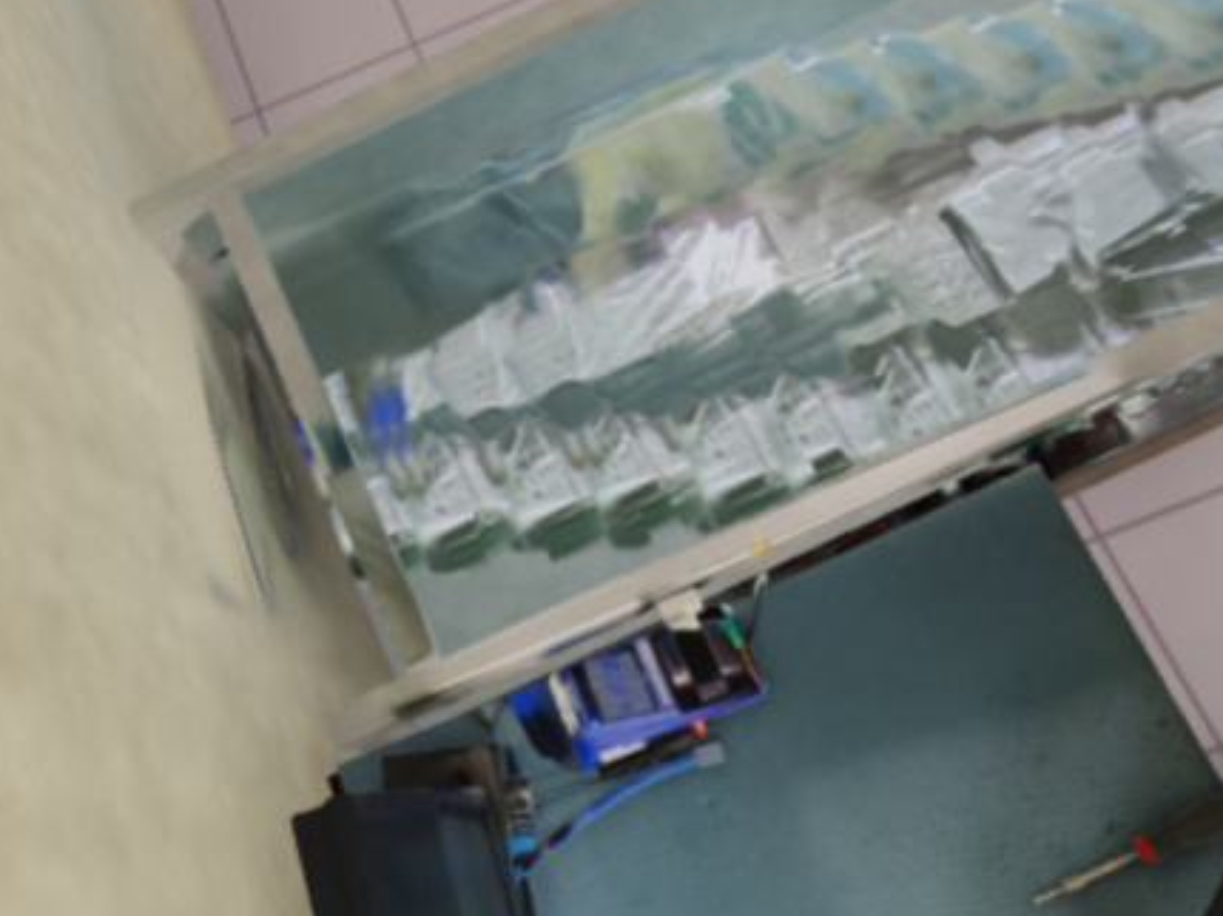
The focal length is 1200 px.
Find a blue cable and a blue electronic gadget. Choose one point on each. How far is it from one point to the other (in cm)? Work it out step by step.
Blue cable: at (703, 755), depth ≈ 89.1 cm
Blue electronic gadget: at (598, 709), depth ≈ 88.1 cm
Difference across the image ≈ 8.8 cm
Depth difference = 89.1 − 88.1 = 1.0 cm
Straight-line distance = √(difference across the image² + depth difference²) = √(8.8² + 1.0²) = 8.9 cm
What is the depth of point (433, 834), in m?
0.698
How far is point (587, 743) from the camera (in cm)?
87.4
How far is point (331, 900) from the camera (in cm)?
57.0
